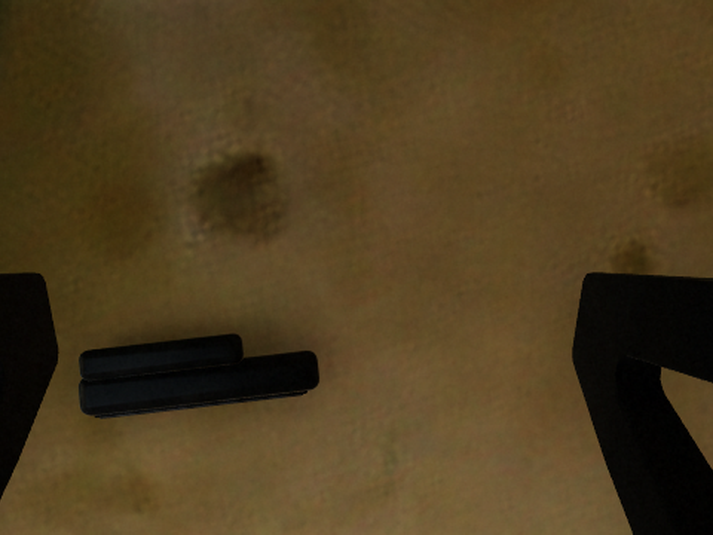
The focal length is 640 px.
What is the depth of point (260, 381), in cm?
12.6
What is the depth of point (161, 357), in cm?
12.4
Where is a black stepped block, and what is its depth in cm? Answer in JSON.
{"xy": [235, 382], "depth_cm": 12.6}
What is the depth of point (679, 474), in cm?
7.3
